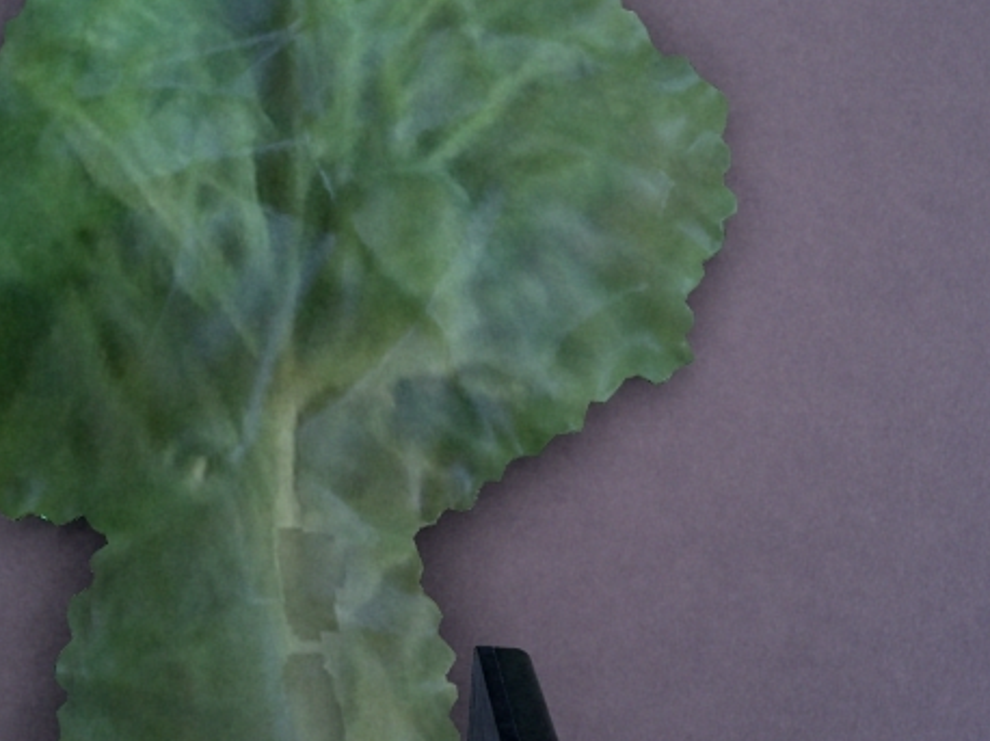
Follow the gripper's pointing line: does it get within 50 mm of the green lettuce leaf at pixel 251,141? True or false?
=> False.
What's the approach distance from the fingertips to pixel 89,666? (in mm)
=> 32 mm.
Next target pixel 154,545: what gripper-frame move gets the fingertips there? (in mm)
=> Left by 11 mm, up by 7 mm, forward by 33 mm.
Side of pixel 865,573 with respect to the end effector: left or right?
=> Right.
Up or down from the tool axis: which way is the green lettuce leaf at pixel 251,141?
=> Up.
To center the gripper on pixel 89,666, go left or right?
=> Left.
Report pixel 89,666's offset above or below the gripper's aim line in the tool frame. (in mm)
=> Down by 11 mm.
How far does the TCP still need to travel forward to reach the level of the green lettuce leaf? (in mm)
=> 43 mm.
